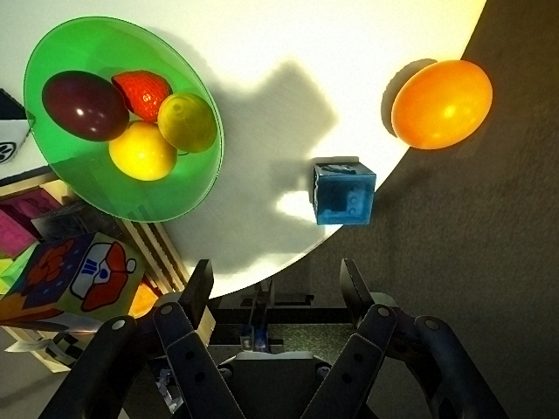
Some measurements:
[INFO] distance between the orange ball located at <424, 124> and the surface at <341, 120>: 8.2 centimetres
[INFO] farther object (the blue block located at <341, 199> | the dark rounded toy located at <83, 118>): the blue block
[INFO] the yellow lemon located at <194, 115> camera range: 18.8 centimetres
[INFO] the orange ball located at <424, 124> distance from lens: 18.3 centimetres
[INFO] the surface at <290, 43> camera range: 21.4 centimetres
[INFO] spatial distance the surface at <290, 43> to the yellow lemon located at <194, 115>: 11.8 centimetres
[INFO] the surface at <148, 241> depth (from camera): 27.9 centimetres
